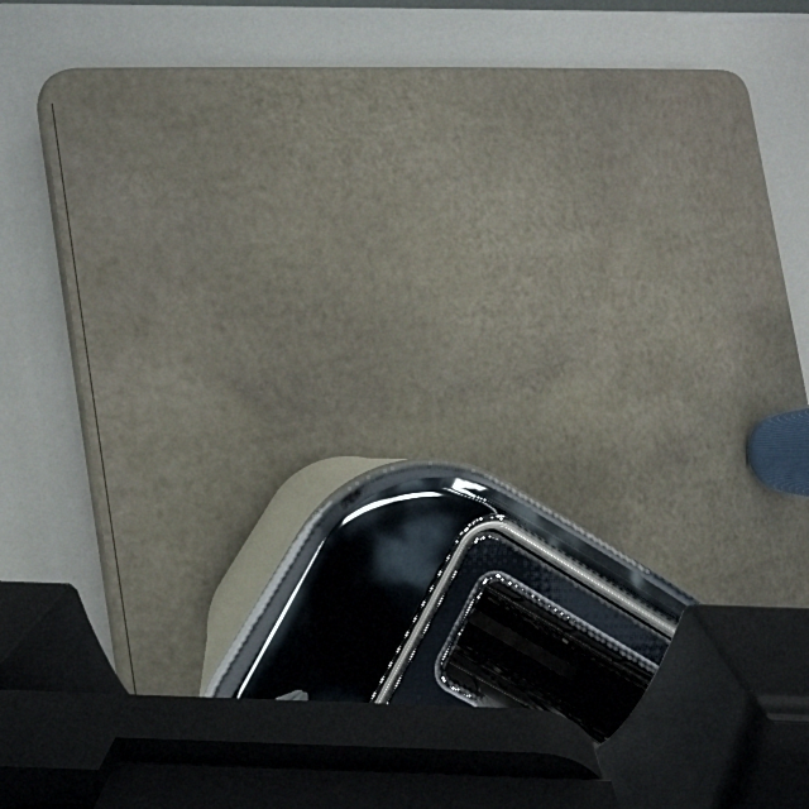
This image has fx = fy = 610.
In the photo, the point at 344,86 is found to the left of the gripper.
Laterally, the point at 659,556 lies away from the gripper tips by 7 inches right.
In gripper coordinates, the vertical delta from the gripper's pointing axis to the point at 344,86 is 6 inches up.
